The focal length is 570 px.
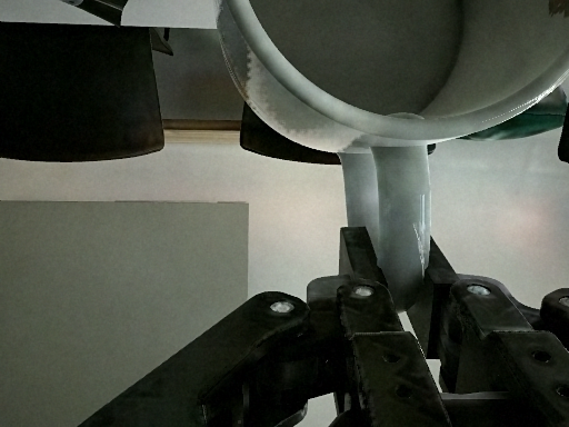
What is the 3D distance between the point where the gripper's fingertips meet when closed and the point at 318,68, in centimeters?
8.0

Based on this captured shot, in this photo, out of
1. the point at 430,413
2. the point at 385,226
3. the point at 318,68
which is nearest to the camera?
the point at 430,413

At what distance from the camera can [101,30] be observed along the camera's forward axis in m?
1.328

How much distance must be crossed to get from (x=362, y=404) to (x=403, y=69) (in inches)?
6.03

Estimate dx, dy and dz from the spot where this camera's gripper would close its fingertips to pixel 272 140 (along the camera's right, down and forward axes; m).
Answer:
(-0.056, -0.180, 1.131)

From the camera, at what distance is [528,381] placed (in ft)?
0.296

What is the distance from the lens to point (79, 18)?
39.8 centimetres

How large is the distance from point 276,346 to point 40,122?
1323 mm

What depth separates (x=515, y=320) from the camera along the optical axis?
0.373 ft

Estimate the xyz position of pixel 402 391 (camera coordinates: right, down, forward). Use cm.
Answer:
(1.9, 2.8, 8.9)

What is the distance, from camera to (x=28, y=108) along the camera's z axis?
129.4 cm

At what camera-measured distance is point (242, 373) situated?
0.341 feet

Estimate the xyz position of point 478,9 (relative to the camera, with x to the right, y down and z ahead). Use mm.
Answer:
(67, -70, 196)

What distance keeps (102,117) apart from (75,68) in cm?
12.7

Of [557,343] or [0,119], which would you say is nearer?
[557,343]

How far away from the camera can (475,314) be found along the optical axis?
0.116 m

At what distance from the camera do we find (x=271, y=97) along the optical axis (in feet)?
0.453

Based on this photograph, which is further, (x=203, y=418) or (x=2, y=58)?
(x=2, y=58)

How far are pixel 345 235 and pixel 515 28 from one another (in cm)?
7.7

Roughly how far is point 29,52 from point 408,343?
55.16 inches

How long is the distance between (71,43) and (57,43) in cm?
3.2

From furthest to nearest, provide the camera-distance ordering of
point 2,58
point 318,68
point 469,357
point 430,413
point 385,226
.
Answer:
point 2,58
point 318,68
point 385,226
point 469,357
point 430,413

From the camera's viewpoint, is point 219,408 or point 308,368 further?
point 308,368

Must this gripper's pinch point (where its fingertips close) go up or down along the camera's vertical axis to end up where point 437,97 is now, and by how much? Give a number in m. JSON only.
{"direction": "up", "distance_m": 0.056}

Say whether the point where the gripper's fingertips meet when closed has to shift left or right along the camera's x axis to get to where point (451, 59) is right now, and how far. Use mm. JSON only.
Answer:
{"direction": "right", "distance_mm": 34}

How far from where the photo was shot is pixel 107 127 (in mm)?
1324

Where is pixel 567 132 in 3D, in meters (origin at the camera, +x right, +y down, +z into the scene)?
(0.899, -0.256, 1.809)
